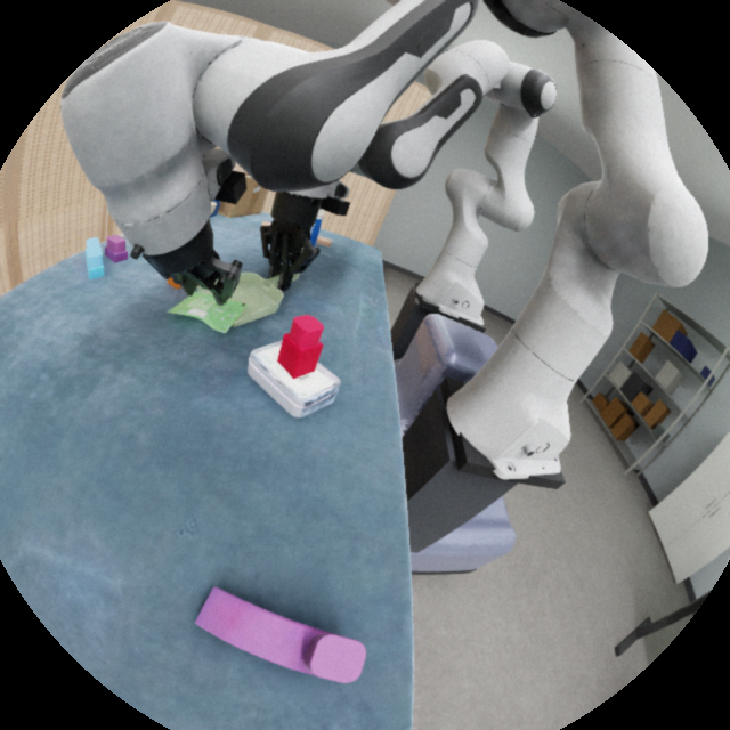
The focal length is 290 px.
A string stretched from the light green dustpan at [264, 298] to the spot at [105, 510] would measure 39.9 cm.
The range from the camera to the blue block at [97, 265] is 31.3 cm.
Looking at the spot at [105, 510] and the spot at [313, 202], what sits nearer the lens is the spot at [105, 510].
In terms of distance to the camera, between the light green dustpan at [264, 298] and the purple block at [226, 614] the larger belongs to the light green dustpan.
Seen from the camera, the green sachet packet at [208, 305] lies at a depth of 37.0 cm.
